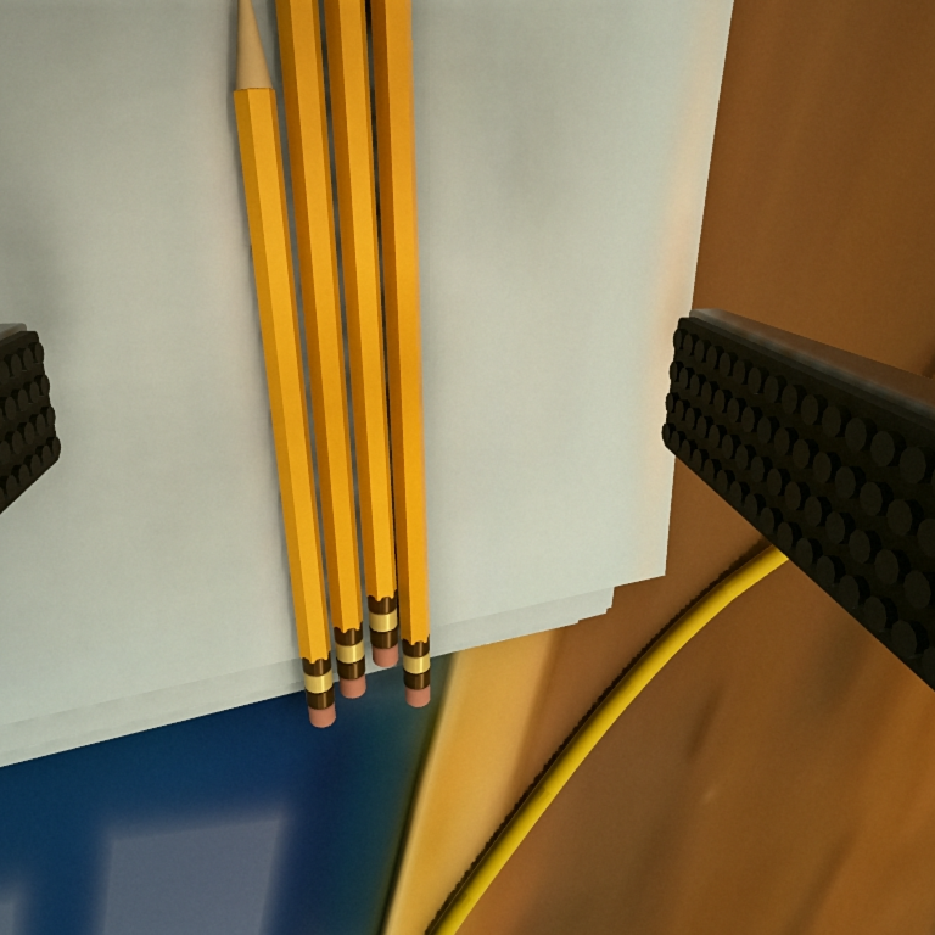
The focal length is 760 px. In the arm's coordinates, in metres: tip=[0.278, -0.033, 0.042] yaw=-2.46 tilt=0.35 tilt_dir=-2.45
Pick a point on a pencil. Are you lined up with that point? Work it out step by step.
Pencil: at (276, 311)
Spot straight below the gripper: (313, 333)
Error right in the image ≈ -0.008 m
Error up in the image ≈ 0.006 m
Image right, in the arm's axes = (cos(yaw), sin(yaw)) = (cos(-2.46), sin(-2.46)) = (-0.777, -0.630)
Image up, in the arm's axes = (-sin(yaw), cos(yaw)) = (0.630, -0.777)
Move = error right * image right + error up * image up = -0.008 * (-0.777, -0.630) + 0.006 * (0.630, -0.777) = (0.010, 0.000) m
Goal = tip + move = (0.278, -0.033) + (0.010, 0.000) = (0.288, -0.033) m
Distance to move = sqrt(0.010^2 + 0.000^2) = 0.010 m
Lined up (within 0.02 m)? 0.010 < 0.02, so yes
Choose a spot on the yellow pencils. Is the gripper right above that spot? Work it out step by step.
Yellow pencils: at (397, 264)
Spot straight below the gripper: (313, 333)
Error right in the image ≈ 0.019 m
Error up in the image ≈ 0.013 m
Image right, in the arm's axes = (cos(yaw), sin(yaw)) = (cos(-2.46), sin(-2.46)) = (-0.777, -0.630)
Image up, in the arm's axes = (-sin(yaw), cos(yaw)) = (0.630, -0.777)
Move = error right * image right + error up * image up = 0.019 * (-0.777, -0.630) + 0.013 * (0.630, -0.777) = (-0.007, -0.022) m
Goal = tip + move = (0.278, -0.033) + (-0.007, -0.022) = (0.271, -0.055) m
Distance to move = sqrt((-0.007)^2 + (-0.022)^2) = 0.023 m
Lined up (within 0.02 m)? 0.023 >= 0.02, so no
